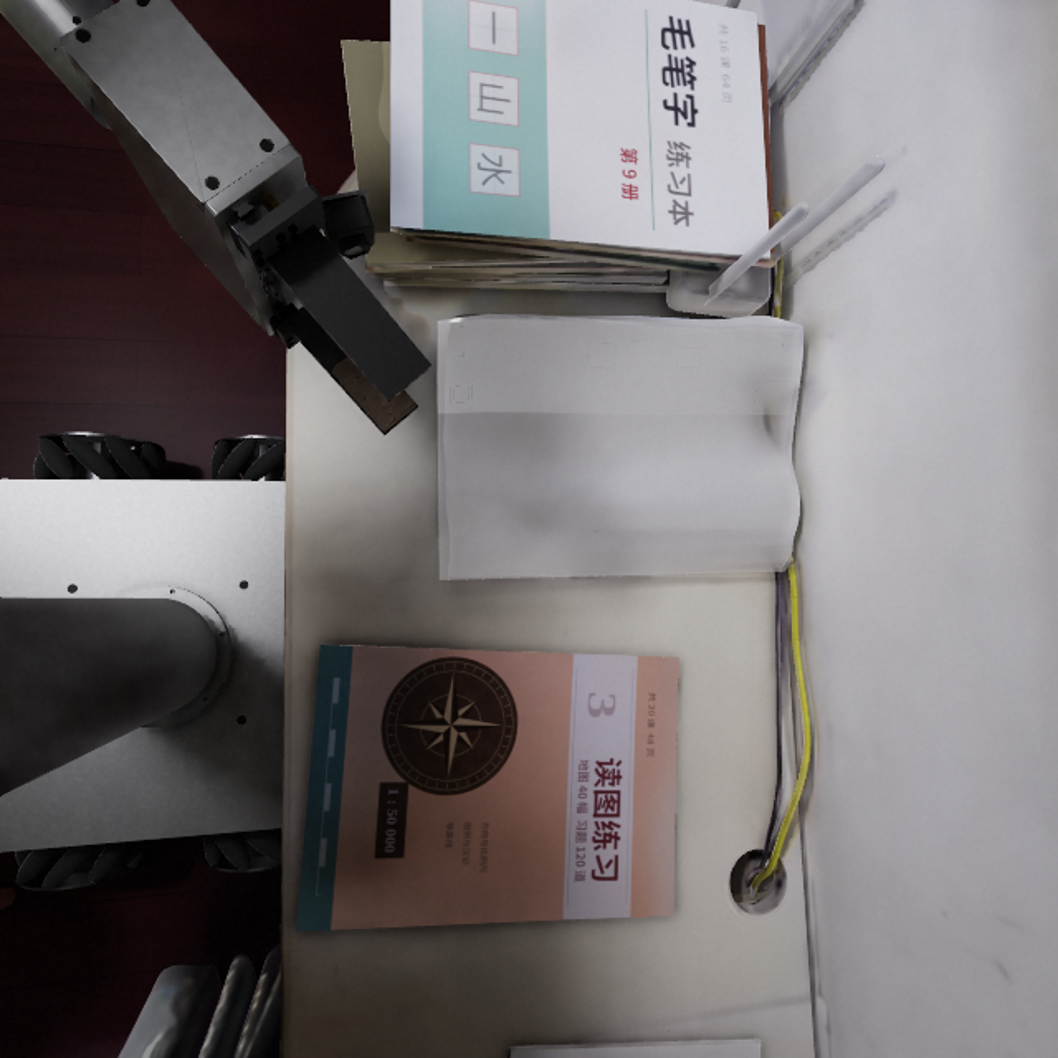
Tell me the width of the salmon pink workbook at (452,779) in the real world. (in inches) Roughly is fine. Digits only. 8
Tell me the width of the white plastic cover at (665,480) in the real world. (in inches) Roughly is fine. Digits only. 8
If you stretched a string from the white plastic cover at (665,480) straight to the yellow cable at (804,706), how long would it be in inches? Roughly is fine. Digits only. 9
Say the depth of the book at (592,265). (in inches) Roughly is fine. Digits only. 22
length the white plastic cover at (665,480) please
(in inches) Roughly is fine. Digits only. 12
